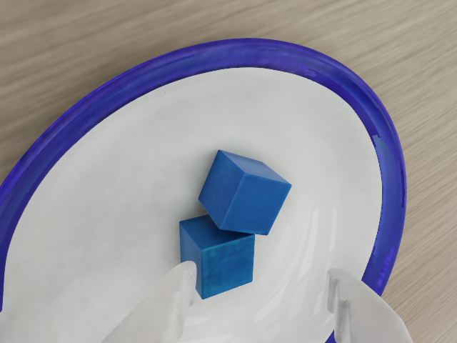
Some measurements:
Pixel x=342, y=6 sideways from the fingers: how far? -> 4 cm to the right
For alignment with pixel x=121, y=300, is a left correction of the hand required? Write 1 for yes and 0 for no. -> 1
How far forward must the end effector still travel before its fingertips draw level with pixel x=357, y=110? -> approximately 2 cm
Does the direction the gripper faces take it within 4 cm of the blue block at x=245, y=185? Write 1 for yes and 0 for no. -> 1
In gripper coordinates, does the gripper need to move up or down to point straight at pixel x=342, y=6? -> up
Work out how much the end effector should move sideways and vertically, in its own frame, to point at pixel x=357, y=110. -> 3 cm to the right, then 5 cm up
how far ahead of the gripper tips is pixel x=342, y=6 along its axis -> approximately 6 cm
